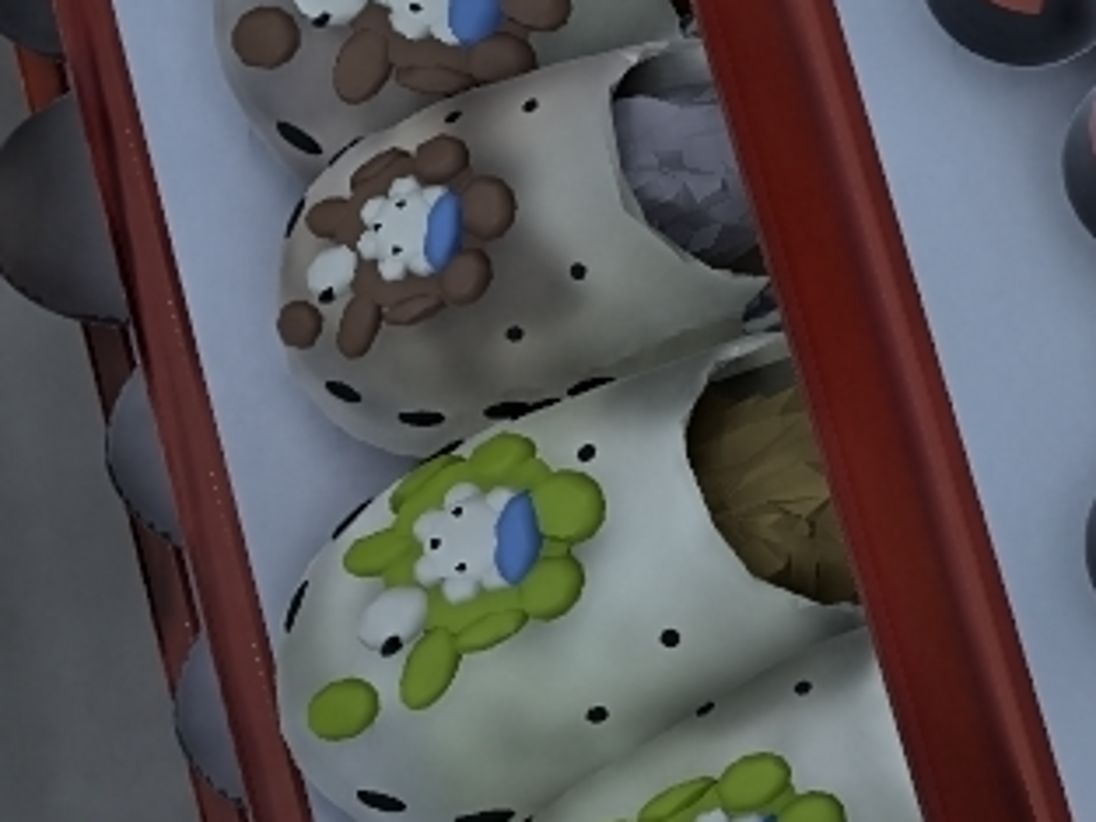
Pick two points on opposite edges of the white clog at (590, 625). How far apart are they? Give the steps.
True size ≈ 7.9 cm
Edges: (474, 437), (658, 734)
Apparent size = √((658 - 474)² + (734 - 437)²) = 349 px
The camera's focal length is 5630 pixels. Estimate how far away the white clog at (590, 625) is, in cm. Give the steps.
Distance = focal length · true size / apparent size = 5630 · 7.9 / 349 = 127.4 cm
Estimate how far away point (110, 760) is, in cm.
202.4
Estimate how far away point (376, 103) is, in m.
1.315
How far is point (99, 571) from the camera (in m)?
2.045
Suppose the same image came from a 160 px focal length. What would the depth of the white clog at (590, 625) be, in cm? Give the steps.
Distance = focal length · true size / apparent size = 160 · 7.9 / 349 = 3.6 cm
